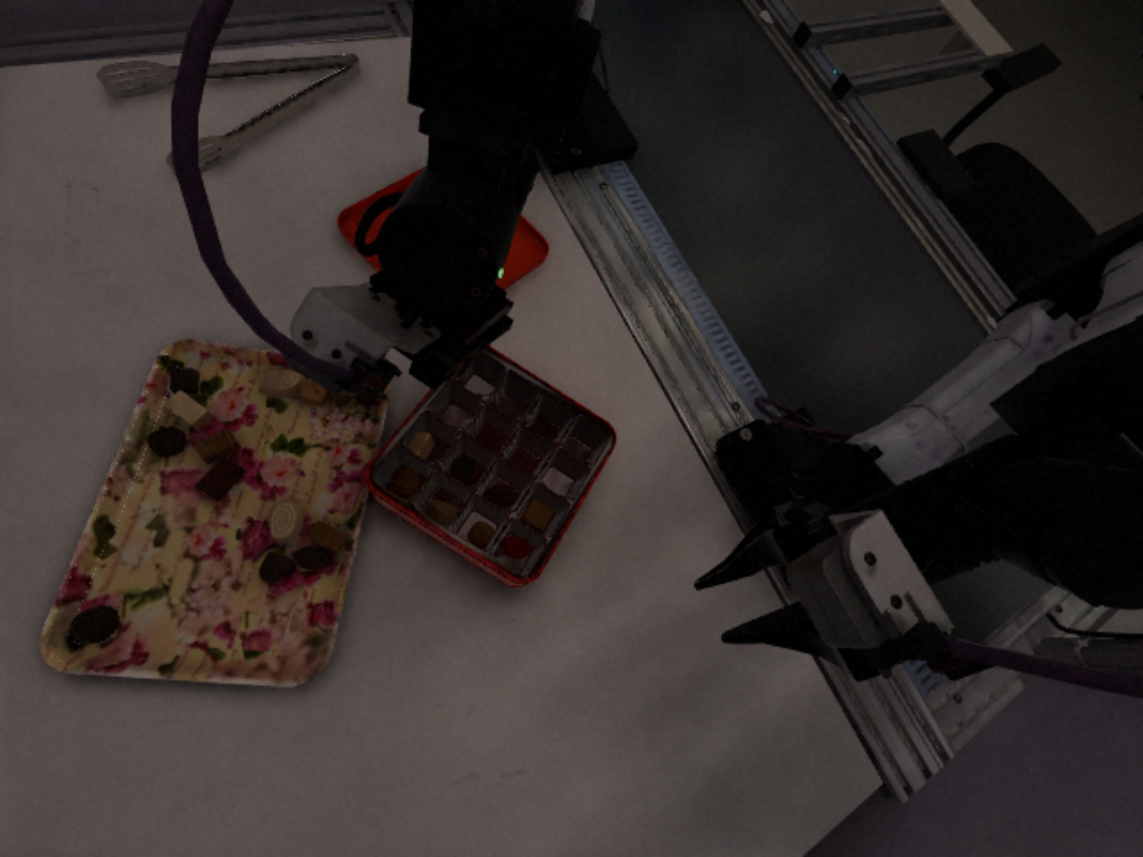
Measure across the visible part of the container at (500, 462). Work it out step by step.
Physical span ≈ 18.1 cm
Edges: (416, 408), (574, 510)
Span in pixels = sqrt((574 - 416)^2 + (510 - 408)^2) = 188 px
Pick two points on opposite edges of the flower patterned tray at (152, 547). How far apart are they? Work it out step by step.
Physical span ≈ 30.2 cm
Edges: (178, 680), (254, 348)
Span in pixels = sqrt((254 - 178)^2 + (680 - 348)^2) = 341 px
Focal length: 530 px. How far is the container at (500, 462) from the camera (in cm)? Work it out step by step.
Depth = focal length * physical span / span in pixels = 530 * 18.1 / 188 = 51.0 cm
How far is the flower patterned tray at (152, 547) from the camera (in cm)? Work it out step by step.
Depth = focal length * physical span / span in pixels = 530 * 30.2 / 341 = 46.9 cm
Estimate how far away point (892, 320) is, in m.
0.780
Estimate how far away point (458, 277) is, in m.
0.249
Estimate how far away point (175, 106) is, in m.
0.154
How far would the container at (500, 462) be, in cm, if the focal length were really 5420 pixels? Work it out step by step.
Depth = focal length * physical span / span in pixels = 5420 * 18.1 / 188 = 521.8 cm
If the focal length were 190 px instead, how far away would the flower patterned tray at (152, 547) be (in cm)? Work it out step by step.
Depth = focal length * physical span / span in pixels = 190 * 30.2 / 341 = 16.8 cm
